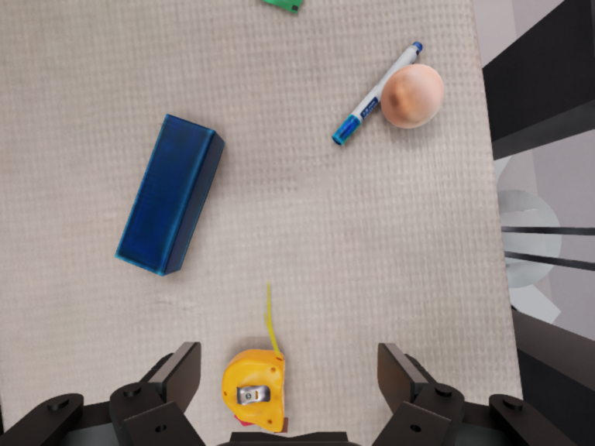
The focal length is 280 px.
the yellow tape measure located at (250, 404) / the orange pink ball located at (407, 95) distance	0.345 m.
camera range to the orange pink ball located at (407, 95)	0.269 m.
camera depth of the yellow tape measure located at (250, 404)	0.287 m.
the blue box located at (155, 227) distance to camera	0.280 m.
